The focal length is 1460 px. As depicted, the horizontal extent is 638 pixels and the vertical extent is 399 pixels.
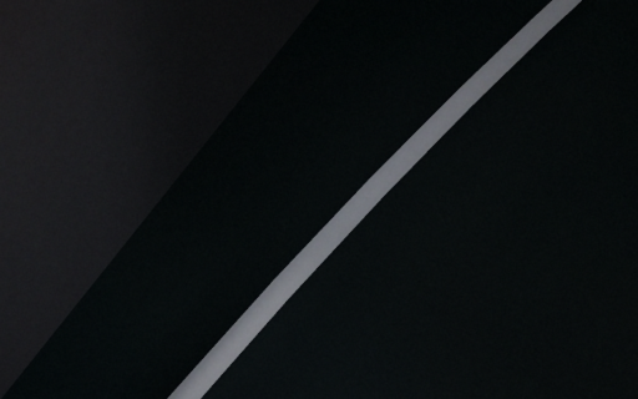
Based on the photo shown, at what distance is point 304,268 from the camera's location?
0.33m

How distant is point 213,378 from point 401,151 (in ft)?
0.25

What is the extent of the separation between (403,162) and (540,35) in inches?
2.34

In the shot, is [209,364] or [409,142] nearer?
[209,364]

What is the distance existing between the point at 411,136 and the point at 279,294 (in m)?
0.06

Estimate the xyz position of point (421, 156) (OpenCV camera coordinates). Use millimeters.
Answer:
(25, -10, 356)

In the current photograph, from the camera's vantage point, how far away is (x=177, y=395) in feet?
1.01

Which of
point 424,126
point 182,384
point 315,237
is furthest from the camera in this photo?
point 424,126

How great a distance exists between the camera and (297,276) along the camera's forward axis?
0.33 meters

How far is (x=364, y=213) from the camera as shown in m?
0.34

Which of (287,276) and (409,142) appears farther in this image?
(409,142)

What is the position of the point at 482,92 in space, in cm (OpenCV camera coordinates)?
(4.1, -2.7, 36.9)

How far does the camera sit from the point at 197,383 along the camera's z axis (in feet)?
1.02

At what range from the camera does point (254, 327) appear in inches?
12.61

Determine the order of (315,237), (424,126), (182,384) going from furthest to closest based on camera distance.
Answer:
1. (424,126)
2. (315,237)
3. (182,384)

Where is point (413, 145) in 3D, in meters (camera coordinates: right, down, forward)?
(0.023, -0.013, 0.354)

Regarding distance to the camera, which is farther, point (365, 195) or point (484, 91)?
point (484, 91)

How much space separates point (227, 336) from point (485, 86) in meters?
0.10

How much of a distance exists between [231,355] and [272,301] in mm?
16

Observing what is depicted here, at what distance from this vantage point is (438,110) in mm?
363

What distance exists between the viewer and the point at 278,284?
0.33 metres

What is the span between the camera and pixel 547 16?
1.260 feet
